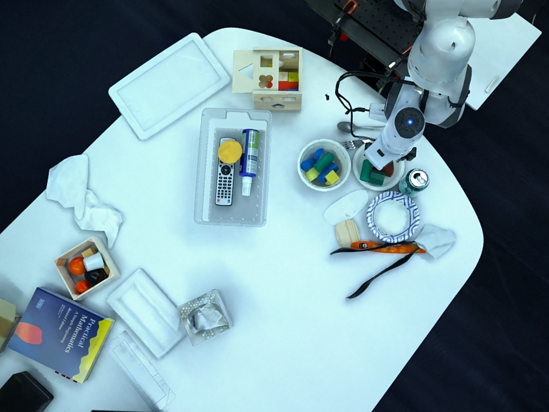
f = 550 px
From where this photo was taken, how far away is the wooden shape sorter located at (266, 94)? 1.53 m.
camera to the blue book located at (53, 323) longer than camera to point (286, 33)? No.
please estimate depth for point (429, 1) 0.95 m.
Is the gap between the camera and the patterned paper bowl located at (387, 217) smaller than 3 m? Yes.
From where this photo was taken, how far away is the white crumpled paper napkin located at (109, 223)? 1.60 m.
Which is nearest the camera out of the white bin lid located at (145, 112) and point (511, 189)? The white bin lid located at (145, 112).
